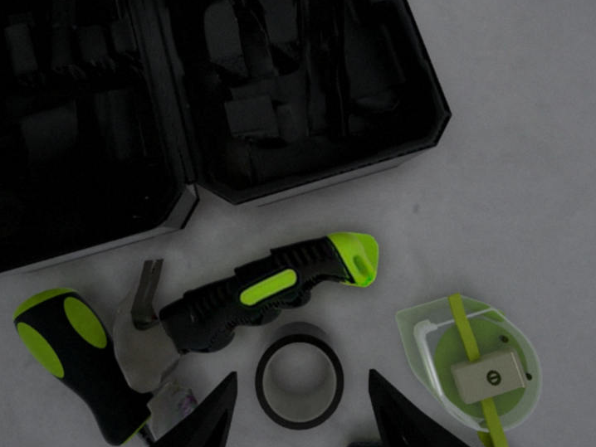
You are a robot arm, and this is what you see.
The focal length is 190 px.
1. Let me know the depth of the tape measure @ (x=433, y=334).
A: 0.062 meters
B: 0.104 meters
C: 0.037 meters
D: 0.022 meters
B: 0.104 meters
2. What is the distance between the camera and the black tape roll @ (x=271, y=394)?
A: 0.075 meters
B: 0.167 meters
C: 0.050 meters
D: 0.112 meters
D: 0.112 meters
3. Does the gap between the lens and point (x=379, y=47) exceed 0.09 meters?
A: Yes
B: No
A: Yes
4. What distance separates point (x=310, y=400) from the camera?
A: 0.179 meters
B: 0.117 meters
B: 0.117 meters
